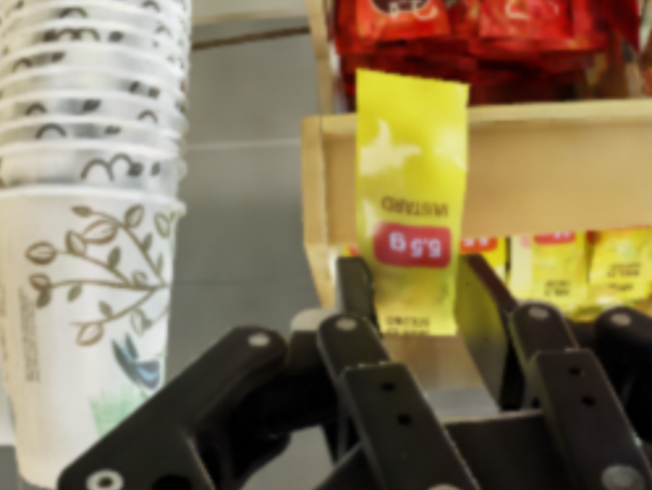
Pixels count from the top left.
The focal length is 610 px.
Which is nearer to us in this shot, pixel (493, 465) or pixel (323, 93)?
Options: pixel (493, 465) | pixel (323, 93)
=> pixel (493, 465)
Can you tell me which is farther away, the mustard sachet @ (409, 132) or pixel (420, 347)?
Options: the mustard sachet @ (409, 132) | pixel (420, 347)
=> pixel (420, 347)
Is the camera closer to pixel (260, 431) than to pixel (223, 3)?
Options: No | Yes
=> Yes
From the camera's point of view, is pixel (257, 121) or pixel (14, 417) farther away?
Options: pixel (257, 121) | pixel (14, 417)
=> pixel (257, 121)
